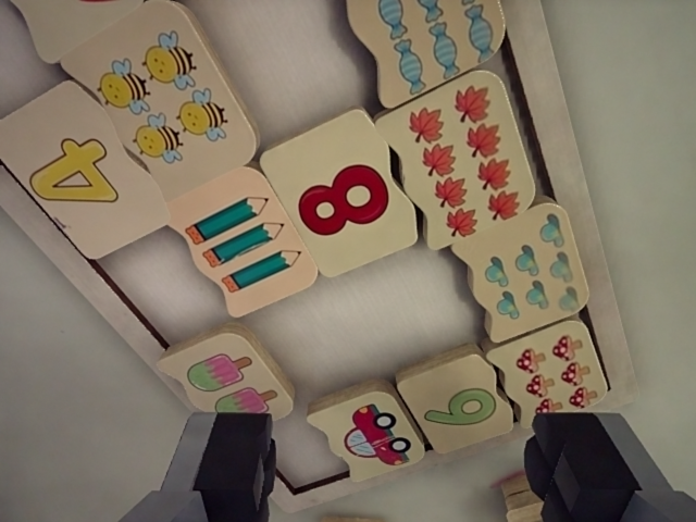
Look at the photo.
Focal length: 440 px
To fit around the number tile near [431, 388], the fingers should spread 2.7 cm.
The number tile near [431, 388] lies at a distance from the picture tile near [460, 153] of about 7.0 cm.
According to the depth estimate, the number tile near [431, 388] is 13.2 cm from the camera.
